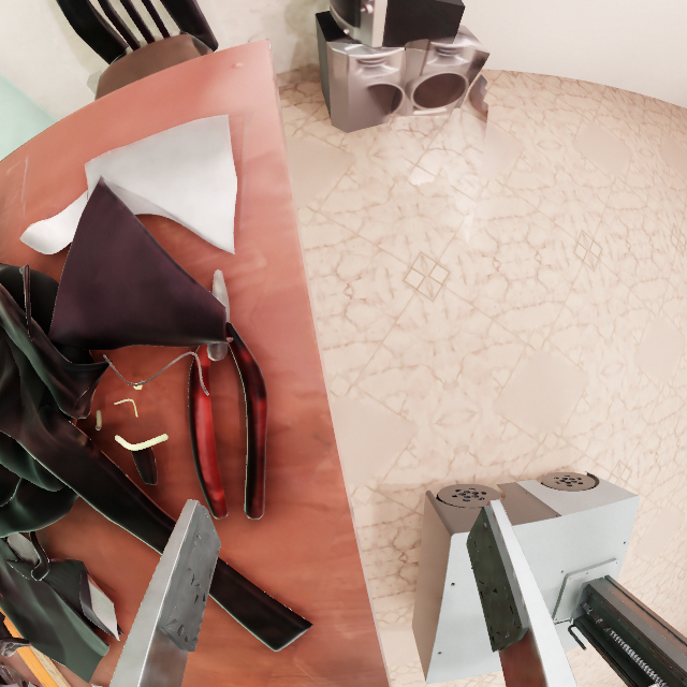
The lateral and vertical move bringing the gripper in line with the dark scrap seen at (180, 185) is 100mm to the left and 105mm up.
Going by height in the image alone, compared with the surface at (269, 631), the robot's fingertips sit higher.
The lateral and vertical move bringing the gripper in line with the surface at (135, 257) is 114mm to the left and 69mm up.
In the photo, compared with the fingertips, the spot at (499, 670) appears lower.
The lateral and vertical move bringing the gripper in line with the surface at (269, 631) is 49mm to the left and 151mm down.
